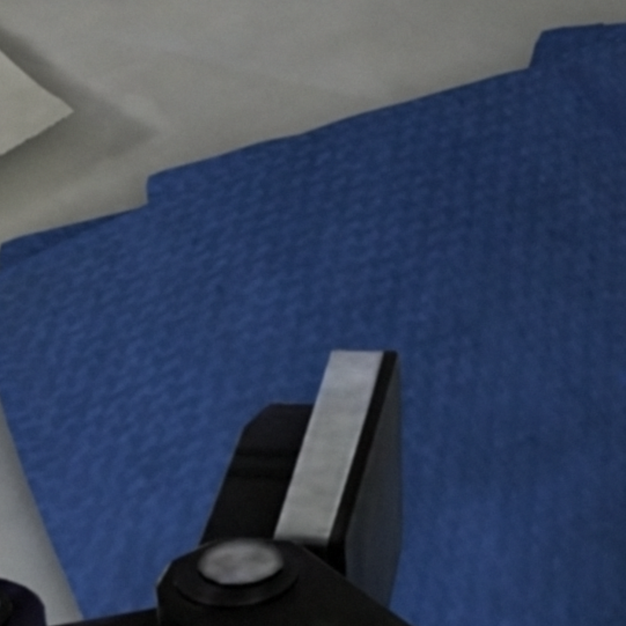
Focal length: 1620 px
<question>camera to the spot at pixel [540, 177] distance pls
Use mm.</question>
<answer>271 millimetres</answer>
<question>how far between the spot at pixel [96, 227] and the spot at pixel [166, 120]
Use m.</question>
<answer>0.050 metres</answer>
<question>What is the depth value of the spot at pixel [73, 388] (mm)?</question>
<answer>250 millimetres</answer>
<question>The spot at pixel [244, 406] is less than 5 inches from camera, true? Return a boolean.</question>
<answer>false</answer>
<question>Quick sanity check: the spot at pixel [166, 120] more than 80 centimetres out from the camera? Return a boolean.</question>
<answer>false</answer>
